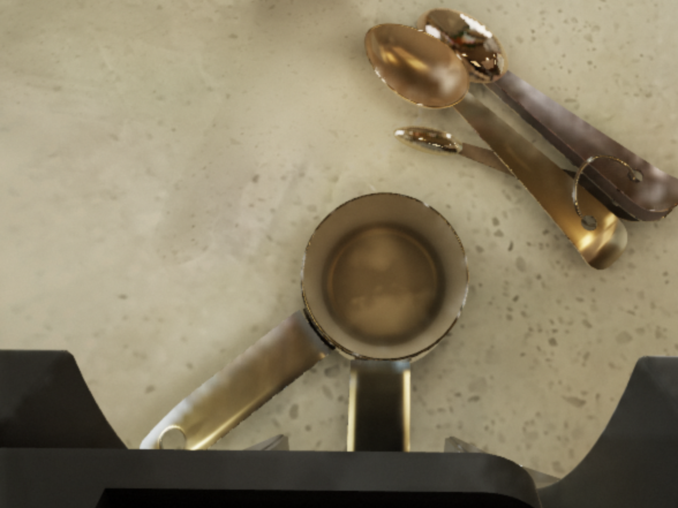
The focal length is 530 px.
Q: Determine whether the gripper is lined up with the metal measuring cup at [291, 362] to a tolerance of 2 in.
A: Yes
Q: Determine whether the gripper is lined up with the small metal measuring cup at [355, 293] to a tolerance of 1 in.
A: Yes
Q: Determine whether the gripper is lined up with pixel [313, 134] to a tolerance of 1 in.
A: No
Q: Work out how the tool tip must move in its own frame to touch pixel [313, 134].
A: 1.0 in to the left; 2.1 in up; 4.6 in forward
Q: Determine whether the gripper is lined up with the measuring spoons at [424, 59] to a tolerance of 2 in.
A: No
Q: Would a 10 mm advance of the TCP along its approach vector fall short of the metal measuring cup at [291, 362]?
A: Yes
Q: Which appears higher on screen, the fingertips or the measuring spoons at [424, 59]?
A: The measuring spoons at [424, 59]
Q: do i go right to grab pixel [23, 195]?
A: No
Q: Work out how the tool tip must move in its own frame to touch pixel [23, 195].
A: 5.8 in to the left; 1.3 in up; 3.8 in forward
